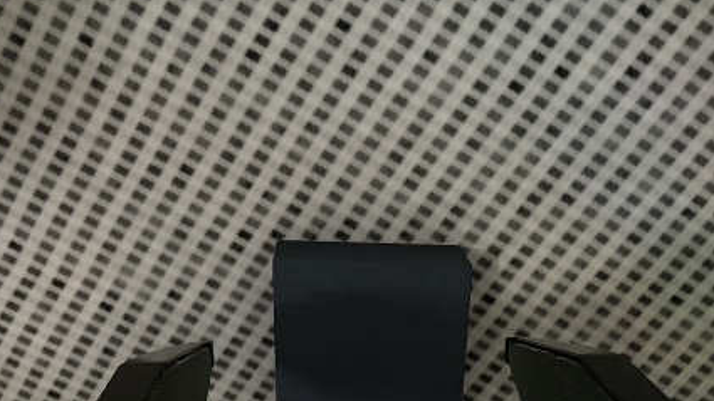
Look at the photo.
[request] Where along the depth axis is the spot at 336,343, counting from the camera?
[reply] 12.7 cm
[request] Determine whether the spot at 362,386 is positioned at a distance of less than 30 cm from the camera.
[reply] yes
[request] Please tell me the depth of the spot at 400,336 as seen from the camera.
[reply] 12.8 cm
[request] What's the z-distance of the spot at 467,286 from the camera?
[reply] 12.5 cm
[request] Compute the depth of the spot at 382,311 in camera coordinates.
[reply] 12.5 cm
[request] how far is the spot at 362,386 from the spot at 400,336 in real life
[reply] 1.6 cm
